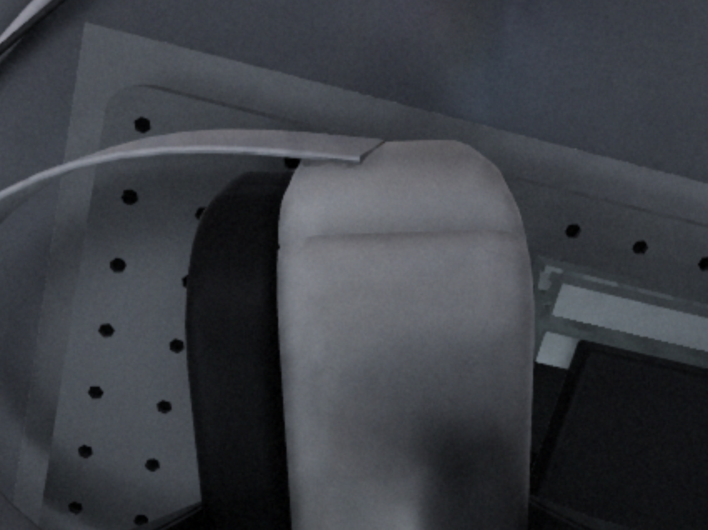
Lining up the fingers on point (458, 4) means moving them 1.3 inches right and 4.4 inches up.
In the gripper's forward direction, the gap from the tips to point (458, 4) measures 4.2 inches.
